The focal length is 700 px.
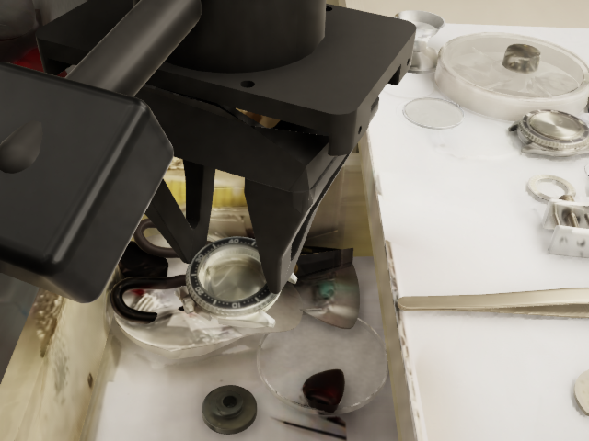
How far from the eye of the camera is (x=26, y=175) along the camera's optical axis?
0.140m

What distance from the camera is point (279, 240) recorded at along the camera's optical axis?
0.735 ft

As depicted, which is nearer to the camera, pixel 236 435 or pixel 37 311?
pixel 37 311

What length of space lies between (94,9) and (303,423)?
31.0 cm

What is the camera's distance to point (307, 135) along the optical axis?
0.201 metres

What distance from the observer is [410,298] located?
0.288 meters

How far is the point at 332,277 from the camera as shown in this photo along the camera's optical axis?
552 mm

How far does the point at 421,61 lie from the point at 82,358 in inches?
11.42

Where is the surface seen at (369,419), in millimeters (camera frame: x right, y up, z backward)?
(49, -129, -455)

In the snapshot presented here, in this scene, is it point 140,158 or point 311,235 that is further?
point 311,235

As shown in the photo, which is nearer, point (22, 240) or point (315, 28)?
point (22, 240)

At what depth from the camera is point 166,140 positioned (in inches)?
6.12

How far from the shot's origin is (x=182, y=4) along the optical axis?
0.572 feet

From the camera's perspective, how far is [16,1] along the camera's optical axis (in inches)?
61.14

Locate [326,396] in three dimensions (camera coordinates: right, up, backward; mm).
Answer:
(20, -112, -446)

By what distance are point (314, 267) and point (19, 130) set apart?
394mm

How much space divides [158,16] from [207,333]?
331mm
